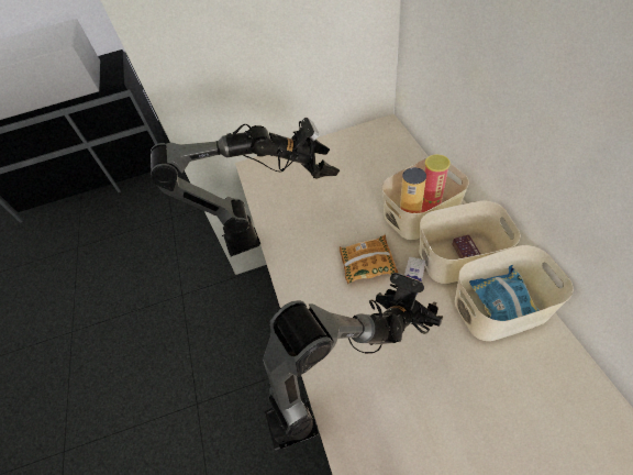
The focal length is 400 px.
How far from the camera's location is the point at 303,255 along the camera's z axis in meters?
1.309

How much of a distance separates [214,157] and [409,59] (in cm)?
80.2

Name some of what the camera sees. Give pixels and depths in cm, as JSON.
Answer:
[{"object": "orange chips can", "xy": [412, 192], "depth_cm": 119.7}, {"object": "orange snack bag", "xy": [370, 258], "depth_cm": 122.8}, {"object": "cream bin", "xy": [556, 296], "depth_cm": 106.0}]

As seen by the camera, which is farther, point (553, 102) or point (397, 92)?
point (397, 92)

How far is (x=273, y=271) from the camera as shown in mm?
1285

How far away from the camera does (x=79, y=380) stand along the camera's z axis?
1.918 m

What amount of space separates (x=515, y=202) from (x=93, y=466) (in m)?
1.907

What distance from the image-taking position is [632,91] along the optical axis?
71.1cm

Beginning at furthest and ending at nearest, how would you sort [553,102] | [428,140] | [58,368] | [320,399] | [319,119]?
[58,368]
[319,119]
[428,140]
[320,399]
[553,102]

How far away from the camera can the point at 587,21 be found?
748 millimetres

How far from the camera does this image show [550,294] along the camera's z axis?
1083mm

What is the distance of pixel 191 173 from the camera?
159.8 cm

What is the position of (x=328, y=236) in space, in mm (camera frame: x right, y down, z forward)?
(37, -2, 1346)

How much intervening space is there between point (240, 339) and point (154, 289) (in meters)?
0.608

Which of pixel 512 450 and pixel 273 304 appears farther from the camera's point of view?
pixel 273 304

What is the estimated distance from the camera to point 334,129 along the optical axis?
5.479 feet

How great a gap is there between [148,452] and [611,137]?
1.906 meters

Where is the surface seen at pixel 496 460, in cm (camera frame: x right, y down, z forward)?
(39.7, 49.2, 91.2)
